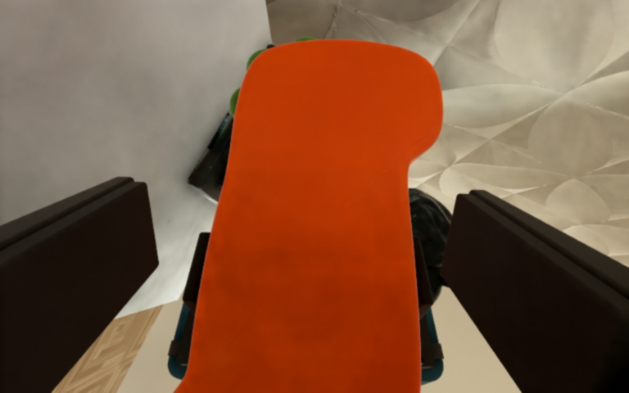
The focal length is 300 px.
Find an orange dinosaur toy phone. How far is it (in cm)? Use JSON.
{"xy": [332, 287], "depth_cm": 8.7}
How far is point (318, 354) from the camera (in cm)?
8.4
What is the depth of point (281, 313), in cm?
8.5
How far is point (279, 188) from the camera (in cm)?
9.2
